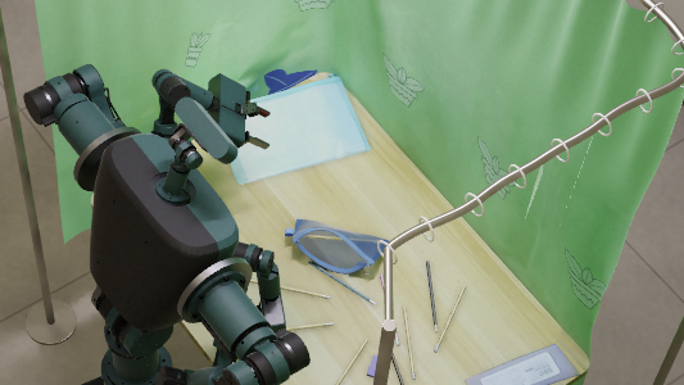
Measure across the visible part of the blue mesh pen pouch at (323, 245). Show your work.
Real size ~ 19.8 cm
Endpoints: (292, 238), (376, 259)
Apparent size = sqrt((376 - 292)**2 + (259 - 238)**2) = 87 px
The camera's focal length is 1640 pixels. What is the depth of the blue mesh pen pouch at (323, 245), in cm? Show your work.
Distance = focal length * real size / apparent size = 1640 * 19.8 / 87 = 373.2 cm
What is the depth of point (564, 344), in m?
3.71
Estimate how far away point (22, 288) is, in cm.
455.1
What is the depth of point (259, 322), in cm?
312.9
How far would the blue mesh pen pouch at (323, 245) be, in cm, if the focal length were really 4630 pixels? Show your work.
Distance = focal length * real size / apparent size = 4630 * 19.8 / 87 = 1053.7 cm
